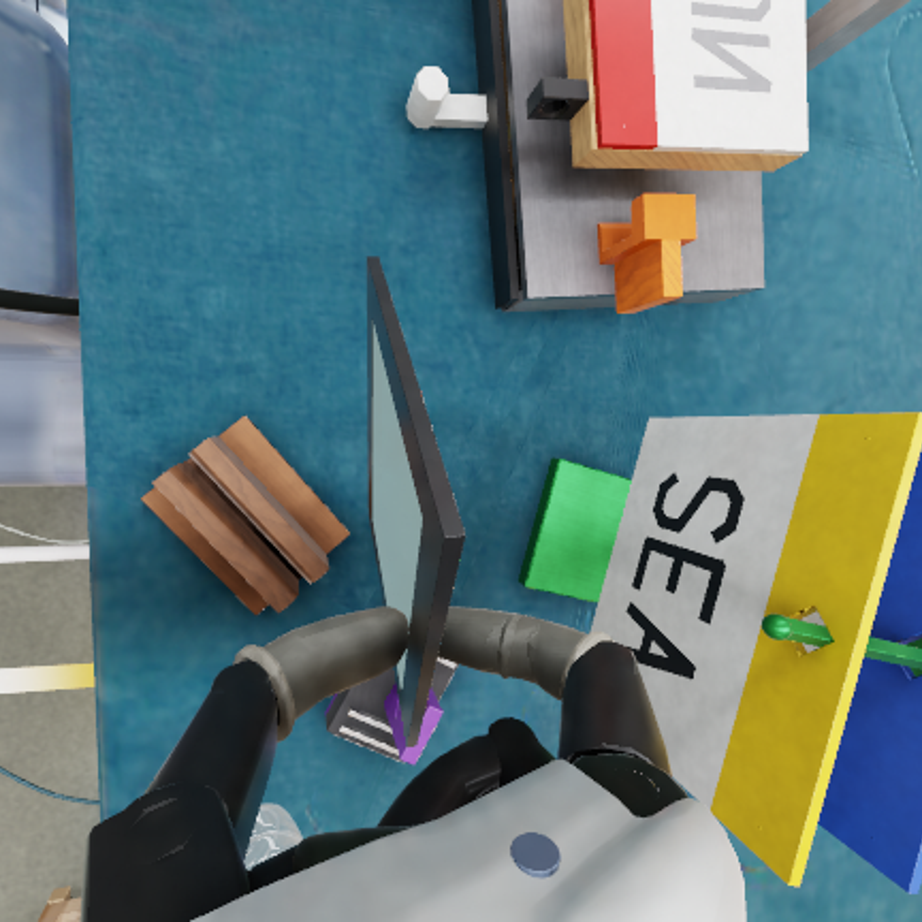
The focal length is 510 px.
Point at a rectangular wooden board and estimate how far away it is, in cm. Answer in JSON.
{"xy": [570, 90], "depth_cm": 21.0}
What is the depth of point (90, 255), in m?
0.26
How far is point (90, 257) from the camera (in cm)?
26.1
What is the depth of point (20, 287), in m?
0.44
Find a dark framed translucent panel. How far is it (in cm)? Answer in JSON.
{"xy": [434, 517], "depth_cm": 9.4}
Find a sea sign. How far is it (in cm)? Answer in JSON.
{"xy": [743, 728], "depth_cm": 15.8}
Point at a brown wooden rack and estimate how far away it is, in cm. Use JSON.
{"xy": [233, 494], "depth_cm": 25.1}
